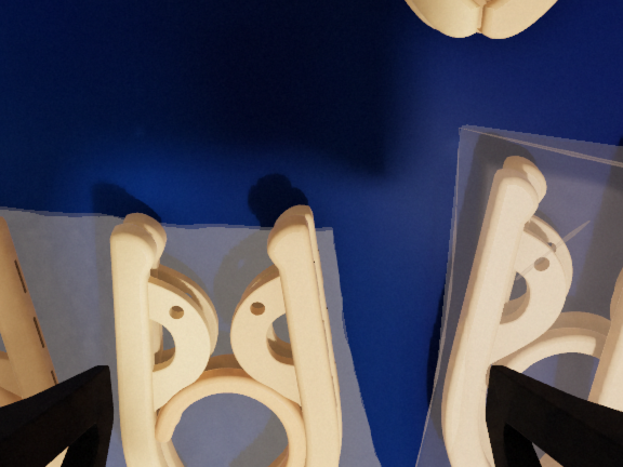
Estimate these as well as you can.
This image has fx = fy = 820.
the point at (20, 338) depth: 25.1 cm.
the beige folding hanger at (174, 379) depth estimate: 25.0 cm.
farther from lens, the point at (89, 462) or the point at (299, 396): The point at (299, 396).
